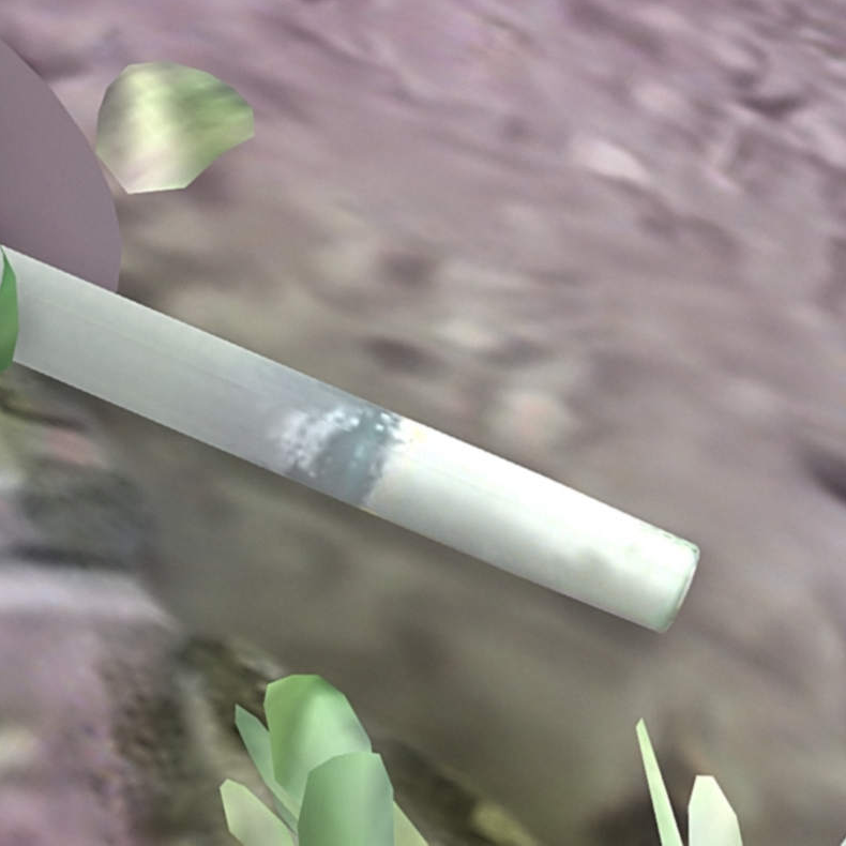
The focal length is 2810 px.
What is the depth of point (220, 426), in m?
0.406
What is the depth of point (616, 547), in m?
0.404
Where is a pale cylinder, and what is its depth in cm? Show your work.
Location: (312, 442)
Opposite edges: (314, 489), (354, 395)
Size in the image = √((354 − 314)² + (489 − 395)²) = 102 px
Physical size ≈ 1.5 cm
Depth = focal length × physical size / size in the image = 2810 × 1.5 / 102 = 41.3 cm
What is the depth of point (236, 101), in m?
0.293
